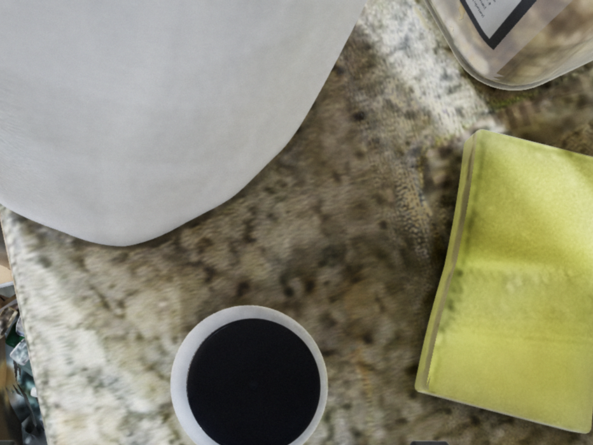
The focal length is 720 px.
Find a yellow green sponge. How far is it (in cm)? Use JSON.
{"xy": [548, 296], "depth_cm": 29.6}
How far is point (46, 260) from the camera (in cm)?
31.6
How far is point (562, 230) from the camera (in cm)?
30.0
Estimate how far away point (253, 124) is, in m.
0.22
